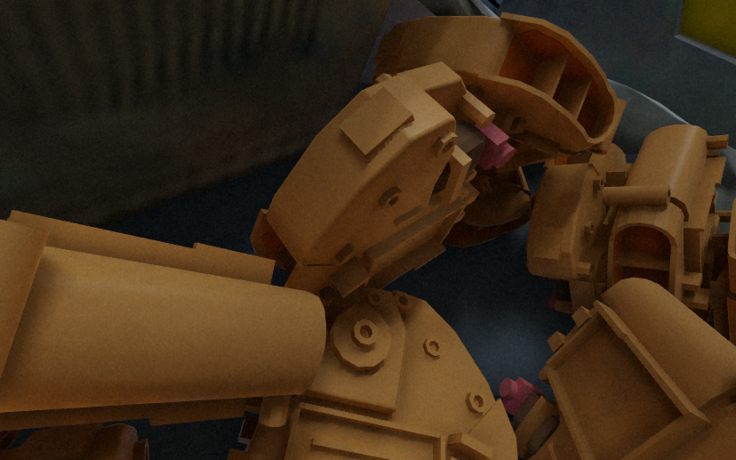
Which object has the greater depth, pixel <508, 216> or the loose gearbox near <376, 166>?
Of the pair pixel <508, 216> and the loose gearbox near <376, 166>, the one farther out is pixel <508, 216>.
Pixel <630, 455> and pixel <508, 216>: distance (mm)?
From pixel <630, 455> to pixel <508, 216> it is 97 mm.
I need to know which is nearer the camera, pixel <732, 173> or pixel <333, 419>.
Between pixel <333, 419> and pixel <732, 173>, the nearer to the camera turns out to be pixel <333, 419>.
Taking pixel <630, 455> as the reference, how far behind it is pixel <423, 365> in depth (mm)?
Pixel <423, 365> is farther from the camera than pixel <630, 455> by 30 mm.
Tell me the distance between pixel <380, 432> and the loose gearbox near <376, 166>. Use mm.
The estimated distance from the loose gearbox near <376, 166> to pixel <380, 432> is 69 mm.
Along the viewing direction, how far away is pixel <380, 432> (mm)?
Seen from the camera, pixel <380, 432> lies at a depth of 92 mm.
